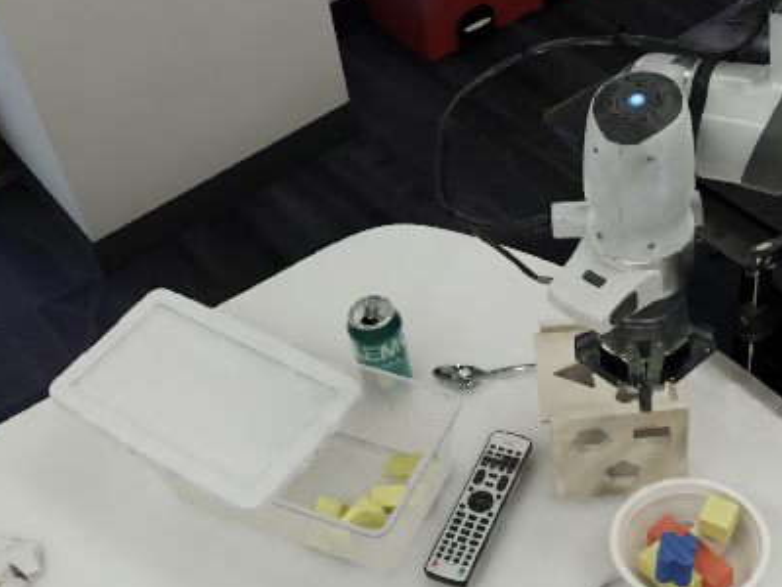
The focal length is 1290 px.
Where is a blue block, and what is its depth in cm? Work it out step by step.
Position in the image: (673, 544)
Edges: (672, 582), (679, 536)
Apparent size = sqrt((679 - 672)^2 + (582 - 536)^2) = 47 px
Actual size ≈ 4.8 cm
Distance = focal length * actual size / apparent size = 1290 * 4.8 / 47 = 131.7 cm
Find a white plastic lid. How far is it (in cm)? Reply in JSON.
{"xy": [257, 386], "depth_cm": 144.7}
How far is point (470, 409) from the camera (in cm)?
152.6
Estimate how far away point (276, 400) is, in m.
1.43
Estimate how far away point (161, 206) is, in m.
2.93
